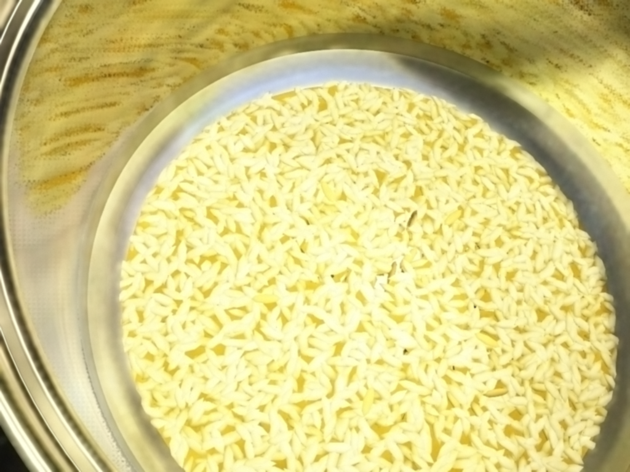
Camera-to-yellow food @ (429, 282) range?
197 mm
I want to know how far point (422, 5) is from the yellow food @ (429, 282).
81 mm
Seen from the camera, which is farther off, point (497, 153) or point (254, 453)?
Point (497, 153)
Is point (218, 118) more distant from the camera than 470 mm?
No
